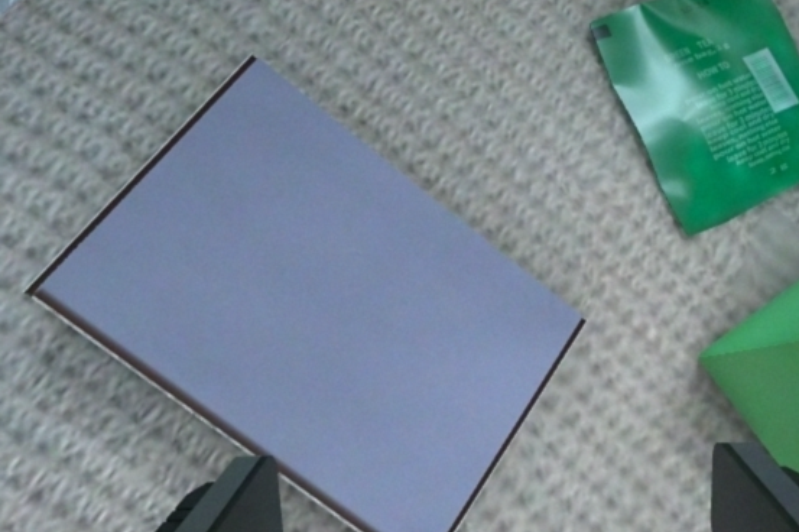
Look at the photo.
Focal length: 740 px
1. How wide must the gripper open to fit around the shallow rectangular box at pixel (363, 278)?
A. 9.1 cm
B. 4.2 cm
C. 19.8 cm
A.
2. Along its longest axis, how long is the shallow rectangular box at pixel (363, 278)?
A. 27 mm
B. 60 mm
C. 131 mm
C.
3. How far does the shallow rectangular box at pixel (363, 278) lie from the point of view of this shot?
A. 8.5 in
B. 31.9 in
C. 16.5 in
A.
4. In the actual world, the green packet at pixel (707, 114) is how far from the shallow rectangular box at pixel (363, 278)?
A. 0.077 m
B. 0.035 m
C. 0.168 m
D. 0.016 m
C.
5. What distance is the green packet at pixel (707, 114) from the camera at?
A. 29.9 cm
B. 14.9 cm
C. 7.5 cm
A.
